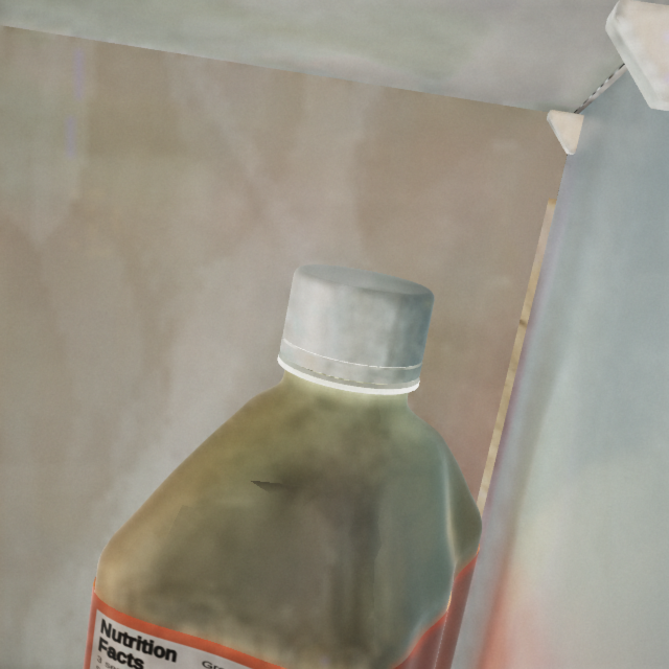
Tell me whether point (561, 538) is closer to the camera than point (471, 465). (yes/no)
yes

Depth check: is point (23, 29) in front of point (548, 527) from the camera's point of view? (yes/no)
no

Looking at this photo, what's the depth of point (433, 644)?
around 17.3 cm

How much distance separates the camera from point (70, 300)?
around 35.0 cm

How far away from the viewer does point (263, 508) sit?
around 15.3 cm

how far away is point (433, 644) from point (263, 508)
around 5.4 cm

